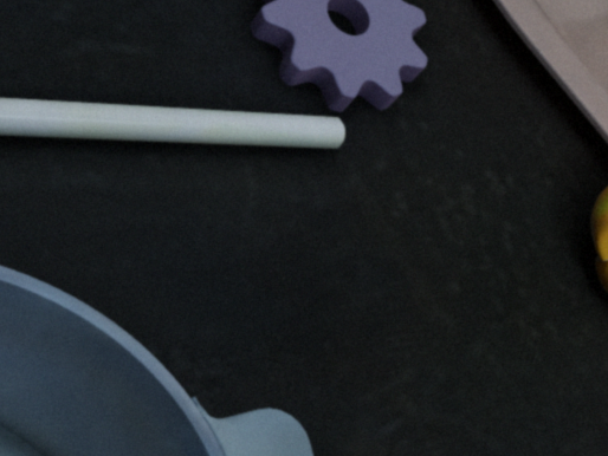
From the lens, the white rod at (289, 129) is about 30.8cm away.
The camera depth at the purple toy gear at (309, 43) is 32.2cm.
Ranking the point at (439, 24) and the point at (160, 431) by depth, the farther comes out as the point at (439, 24).
When the point at (85, 321) and the point at (53, 137) are compared by distance to the camera, the closer is the point at (85, 321).
